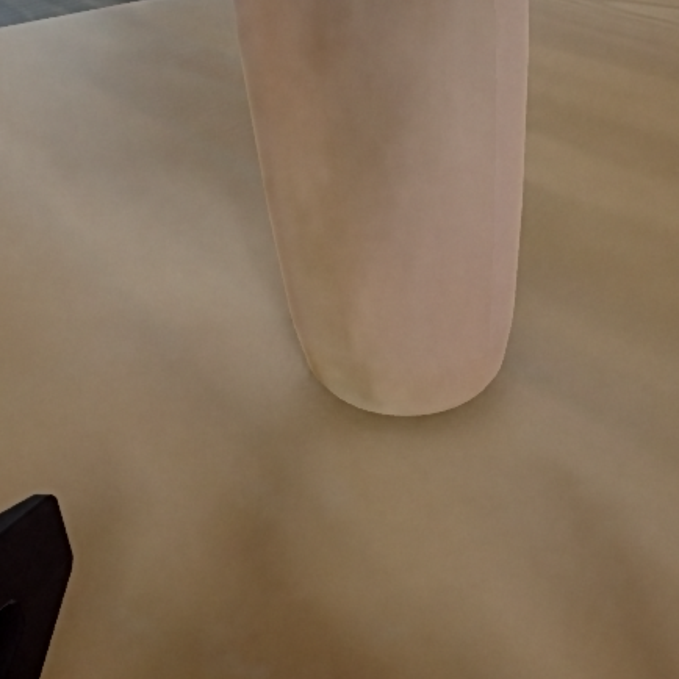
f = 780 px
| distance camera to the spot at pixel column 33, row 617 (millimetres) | 108 |
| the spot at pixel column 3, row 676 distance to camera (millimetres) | 102 |
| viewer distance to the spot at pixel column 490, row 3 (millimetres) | 134 |
